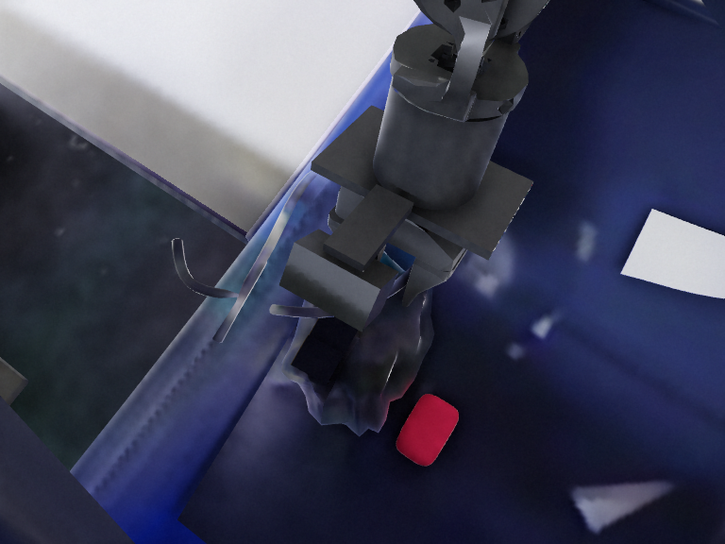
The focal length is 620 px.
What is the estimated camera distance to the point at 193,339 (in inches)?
14.94

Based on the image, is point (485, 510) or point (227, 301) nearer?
point (227, 301)

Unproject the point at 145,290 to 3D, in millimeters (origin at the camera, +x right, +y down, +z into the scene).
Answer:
(-301, 26, 861)

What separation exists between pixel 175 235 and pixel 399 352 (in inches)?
21.60

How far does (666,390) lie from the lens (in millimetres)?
427

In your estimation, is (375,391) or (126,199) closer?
(375,391)

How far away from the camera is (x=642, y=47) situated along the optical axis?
0.430 metres

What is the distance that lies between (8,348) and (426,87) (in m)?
0.809

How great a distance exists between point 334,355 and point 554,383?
0.536ft

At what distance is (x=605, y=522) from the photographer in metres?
0.446

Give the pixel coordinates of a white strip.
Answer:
(679,264)

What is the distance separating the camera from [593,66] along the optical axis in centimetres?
43.9

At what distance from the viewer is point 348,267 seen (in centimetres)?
25.9

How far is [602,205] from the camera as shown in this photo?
42.7 centimetres

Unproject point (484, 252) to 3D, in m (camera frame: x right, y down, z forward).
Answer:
(0.059, -0.009, 0.298)

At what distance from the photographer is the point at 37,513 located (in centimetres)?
12.6

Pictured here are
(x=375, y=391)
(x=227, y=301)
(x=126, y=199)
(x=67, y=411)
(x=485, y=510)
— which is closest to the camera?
(x=227, y=301)

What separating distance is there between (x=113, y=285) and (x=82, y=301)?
0.048m
